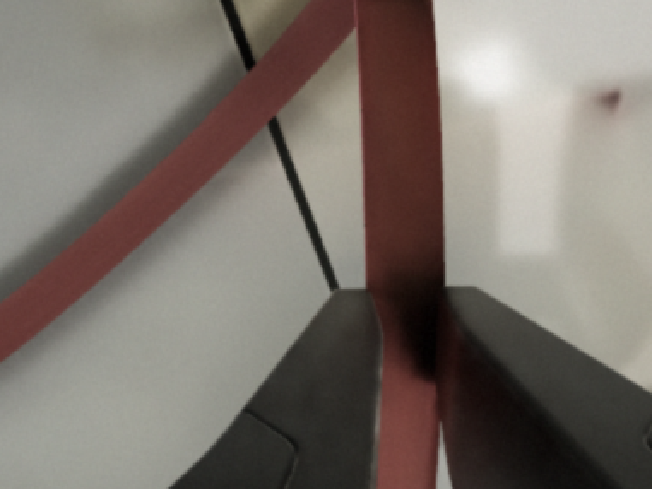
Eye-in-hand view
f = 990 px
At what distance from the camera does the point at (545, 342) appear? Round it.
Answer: 0.09 metres
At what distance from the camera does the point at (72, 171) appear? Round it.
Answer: 0.16 metres
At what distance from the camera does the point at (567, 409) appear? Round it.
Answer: 0.08 metres
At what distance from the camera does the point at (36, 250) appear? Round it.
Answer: 0.17 metres
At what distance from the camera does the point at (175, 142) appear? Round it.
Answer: 0.16 metres
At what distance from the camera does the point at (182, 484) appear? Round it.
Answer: 0.07 metres
